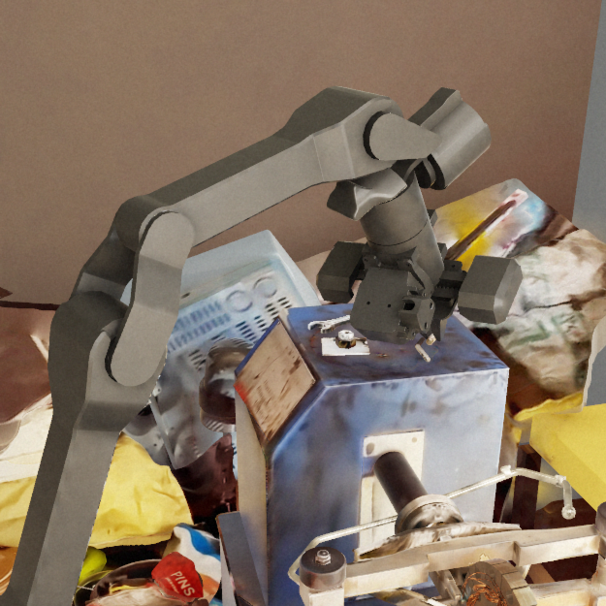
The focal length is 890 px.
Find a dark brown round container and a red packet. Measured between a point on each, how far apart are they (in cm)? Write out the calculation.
Dark brown round container: at (129, 569), depth ~ 126.7 cm
Red packet: at (169, 568), depth ~ 124.0 cm
Difference across the image ~ 6.3 cm
Depth difference = 126.7 - 124.0 = 2.7 cm
Total distance = sqrt(difference across the image**2 + depth difference**2) = sqrt(6.3**2 + 2.7**2) = 6.9 cm
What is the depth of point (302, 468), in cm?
85.6
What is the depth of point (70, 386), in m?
0.61
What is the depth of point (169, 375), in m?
1.74
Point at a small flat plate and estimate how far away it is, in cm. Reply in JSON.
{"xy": [326, 345], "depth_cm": 90.4}
